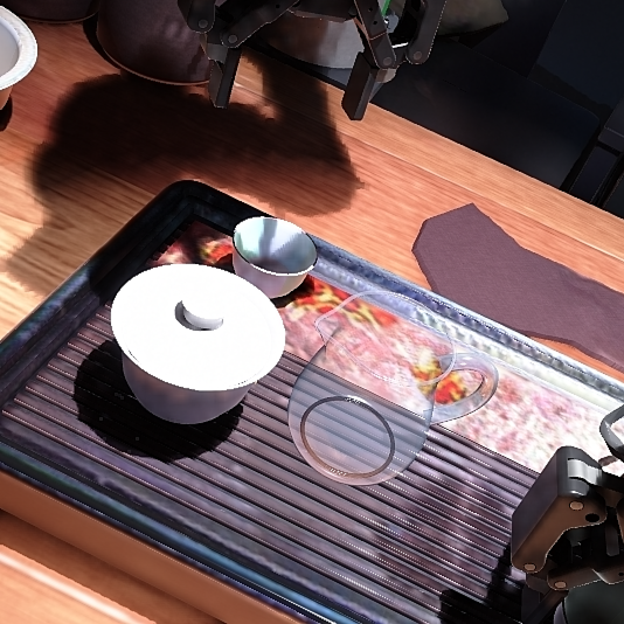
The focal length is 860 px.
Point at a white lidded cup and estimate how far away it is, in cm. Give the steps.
Pixel: (172, 403)
Endpoints: (132, 279), (246, 393)
Apparent size = √((246 − 132)² + (393 − 279)²) = 161 px
True size ≈ 8.5 cm
Depth = focal length × true size ÷ apparent size = 860 × 8.5 ÷ 161 = 45.4 cm
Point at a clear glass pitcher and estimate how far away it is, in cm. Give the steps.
Pixel: (379, 403)
Endpoints: (295, 448), (445, 324)
Apparent size = √((445 − 295)² + (448 − 324)²) = 195 px
True size ≈ 10.3 cm
Depth = focal length × true size ÷ apparent size = 860 × 10.3 ÷ 195 = 45.4 cm
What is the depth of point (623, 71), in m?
2.069
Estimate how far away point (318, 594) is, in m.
0.418
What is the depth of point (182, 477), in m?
0.438
